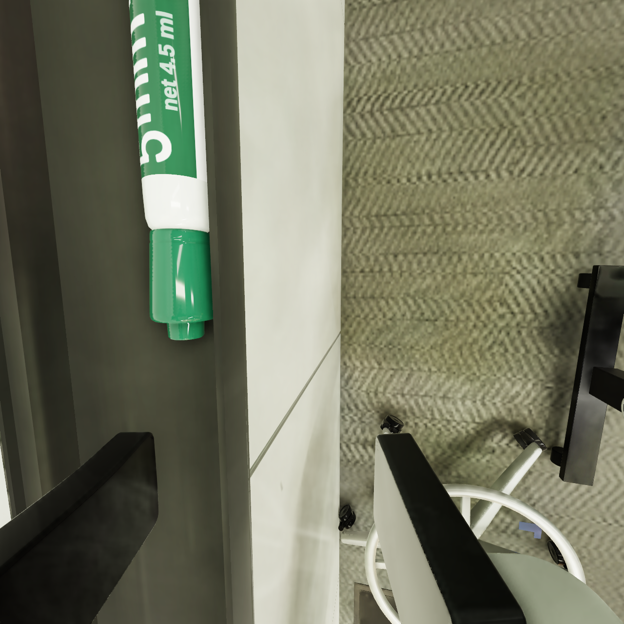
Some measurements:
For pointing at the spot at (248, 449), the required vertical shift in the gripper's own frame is down.
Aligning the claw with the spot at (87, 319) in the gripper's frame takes 7.0 cm to the left and 2.9 cm up.
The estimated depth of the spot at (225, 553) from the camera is 9.0 cm.
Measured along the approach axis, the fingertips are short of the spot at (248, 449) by 3.1 cm.
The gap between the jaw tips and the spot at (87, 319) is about 8.6 cm.
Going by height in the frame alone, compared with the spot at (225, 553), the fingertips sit higher.
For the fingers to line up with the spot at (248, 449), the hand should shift 1.1 cm to the left.
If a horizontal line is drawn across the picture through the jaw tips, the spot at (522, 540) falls below it.
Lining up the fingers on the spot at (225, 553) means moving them 1.6 cm to the left and 3.9 cm down.
